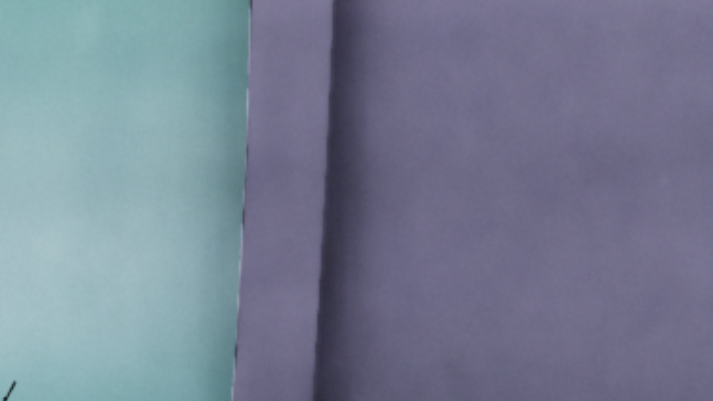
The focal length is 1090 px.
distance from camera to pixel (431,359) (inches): 6
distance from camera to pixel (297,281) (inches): 6
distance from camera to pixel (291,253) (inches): 6
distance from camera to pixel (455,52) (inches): 6
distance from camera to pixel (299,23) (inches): 6
